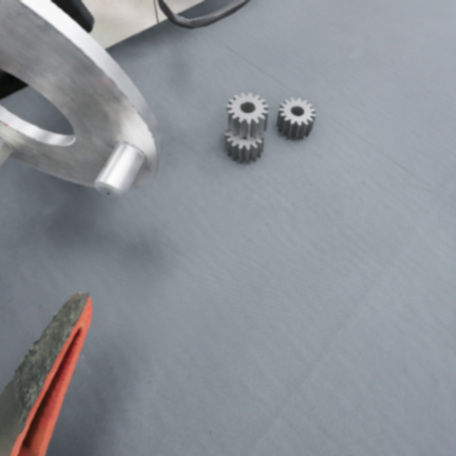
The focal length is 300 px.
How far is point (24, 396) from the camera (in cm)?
10.9
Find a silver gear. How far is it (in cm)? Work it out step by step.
Pixel: (295, 112)
Endpoints: (293, 137), (299, 98)
Size in pixels = √((299 − 293)² + (137 − 98)²) = 39 px
True size ≈ 4.4 cm
Depth = focal length × true size / size in pixels = 300 × 4.4 / 39 = 33.8 cm
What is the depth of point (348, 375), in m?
0.25
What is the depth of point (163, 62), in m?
0.39
